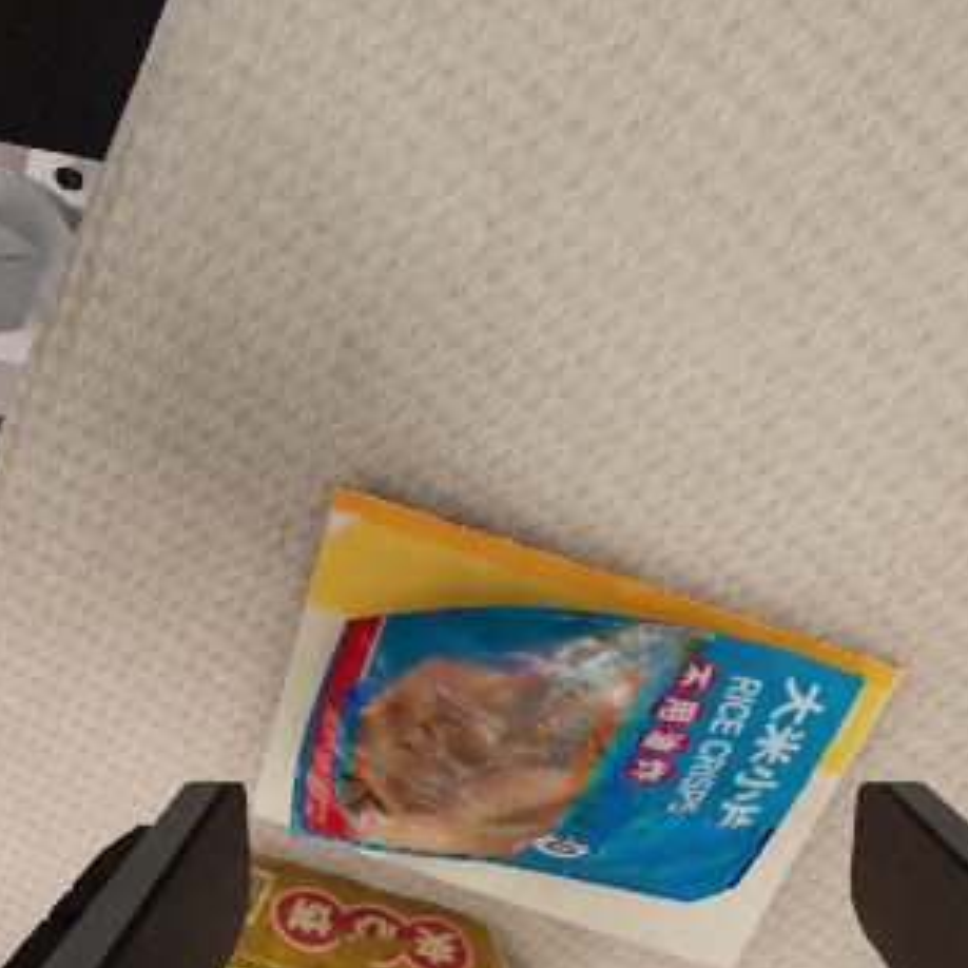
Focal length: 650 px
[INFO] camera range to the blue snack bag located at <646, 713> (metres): 0.22
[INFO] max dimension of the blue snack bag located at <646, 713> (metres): 0.18
